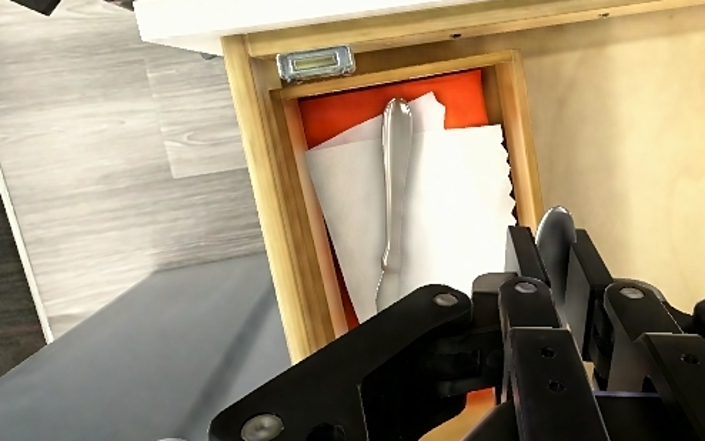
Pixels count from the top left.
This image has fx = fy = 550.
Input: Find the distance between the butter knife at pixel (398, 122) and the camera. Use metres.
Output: 0.362 m
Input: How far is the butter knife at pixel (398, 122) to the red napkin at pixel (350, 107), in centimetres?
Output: 3.5 cm
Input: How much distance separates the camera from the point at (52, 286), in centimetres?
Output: 120.9 cm
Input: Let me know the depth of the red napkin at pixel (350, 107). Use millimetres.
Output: 373 mm
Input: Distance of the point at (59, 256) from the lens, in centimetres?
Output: 119.3 cm
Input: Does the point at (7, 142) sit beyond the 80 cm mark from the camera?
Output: yes
